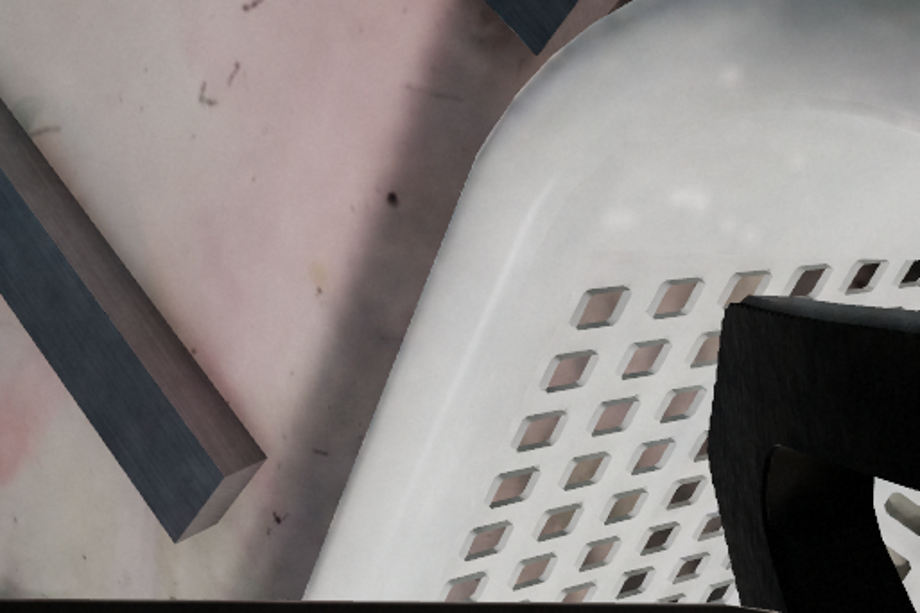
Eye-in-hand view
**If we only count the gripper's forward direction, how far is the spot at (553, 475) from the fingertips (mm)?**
about 77 millimetres

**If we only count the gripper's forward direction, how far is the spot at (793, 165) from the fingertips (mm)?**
about 65 millimetres

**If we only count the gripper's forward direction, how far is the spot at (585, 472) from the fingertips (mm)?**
about 163 millimetres

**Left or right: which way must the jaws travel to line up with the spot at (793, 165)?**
right

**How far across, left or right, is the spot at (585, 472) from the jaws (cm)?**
5.7 centimetres to the right

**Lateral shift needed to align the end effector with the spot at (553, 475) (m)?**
0.035 metres to the right

